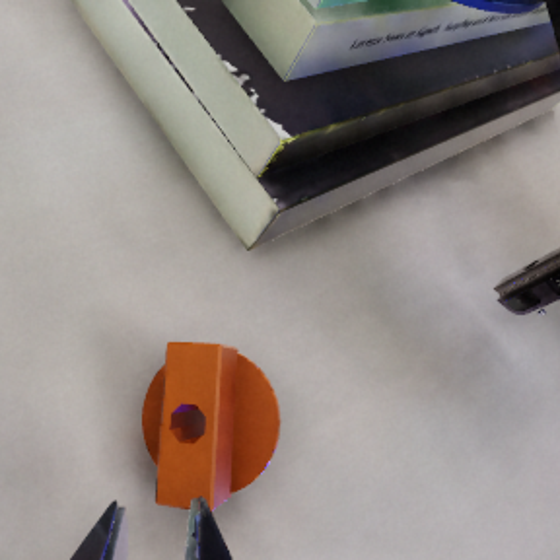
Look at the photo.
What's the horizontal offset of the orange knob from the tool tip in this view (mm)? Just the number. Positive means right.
+13
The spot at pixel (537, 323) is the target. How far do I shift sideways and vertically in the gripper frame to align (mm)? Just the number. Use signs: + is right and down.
(+175, +23)
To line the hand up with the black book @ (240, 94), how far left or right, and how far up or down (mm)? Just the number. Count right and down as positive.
(+26, -81)
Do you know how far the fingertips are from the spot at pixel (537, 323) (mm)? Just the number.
218
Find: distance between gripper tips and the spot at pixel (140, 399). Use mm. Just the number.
53
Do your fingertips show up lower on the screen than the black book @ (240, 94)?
yes
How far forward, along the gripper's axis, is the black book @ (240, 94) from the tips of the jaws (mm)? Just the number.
96
